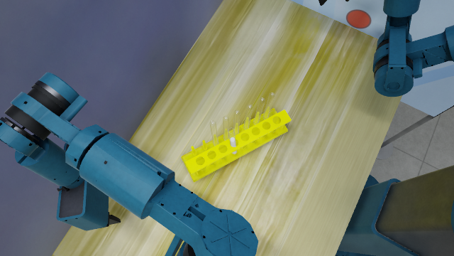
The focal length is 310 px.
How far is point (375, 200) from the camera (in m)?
0.741
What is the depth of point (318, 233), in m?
0.788
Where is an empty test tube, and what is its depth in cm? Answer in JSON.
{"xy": [266, 113], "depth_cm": 83.2}
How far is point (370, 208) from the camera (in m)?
0.745
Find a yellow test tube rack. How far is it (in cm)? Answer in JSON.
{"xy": [274, 129], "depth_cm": 78.8}
